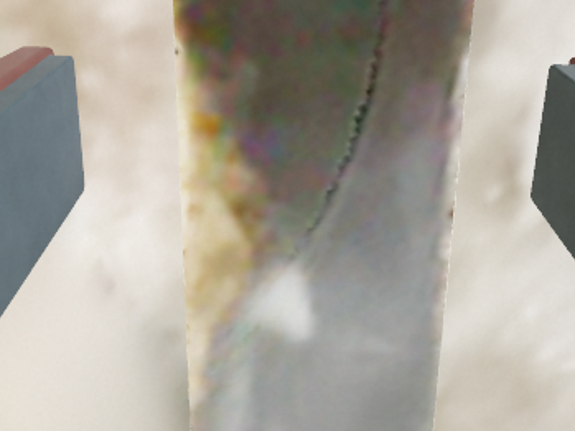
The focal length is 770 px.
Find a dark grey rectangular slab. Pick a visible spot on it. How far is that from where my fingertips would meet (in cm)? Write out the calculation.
Where the fingertips would meet: at (307, 115), depth ≈ 11.1 cm
Dark grey rectangular slab: at (358, 76), depth ≈ 12.3 cm
Forward = object depth - fingertip depth = 12.3 - 11.1 = 1.2 cm
Right of the fingertips ≈ 0.8 cm
Down from the fingertips ≈ -0.7 cm
Distance = √(forward² + right² + down²) = √(1.2² + 0.8² + (-0.7)²) = 1.6 cm
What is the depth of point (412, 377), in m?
0.143
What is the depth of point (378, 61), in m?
0.122
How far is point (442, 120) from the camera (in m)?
0.125
